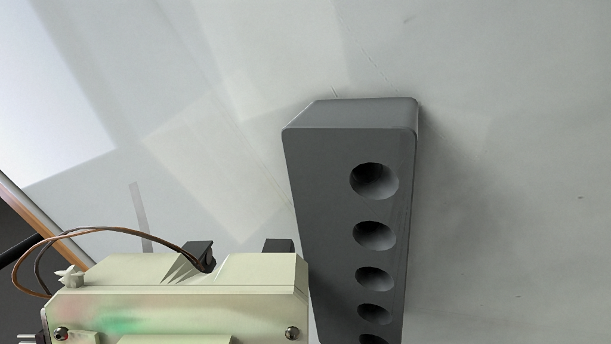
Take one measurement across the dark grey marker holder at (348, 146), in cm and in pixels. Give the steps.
Real size: about 4.8 cm
Opposite edges: (295, 220), (411, 220)
Size in pixels = 411 - 295 = 116 px
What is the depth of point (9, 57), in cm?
18.8
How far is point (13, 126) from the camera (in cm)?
23.3
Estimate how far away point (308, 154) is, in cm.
10.1
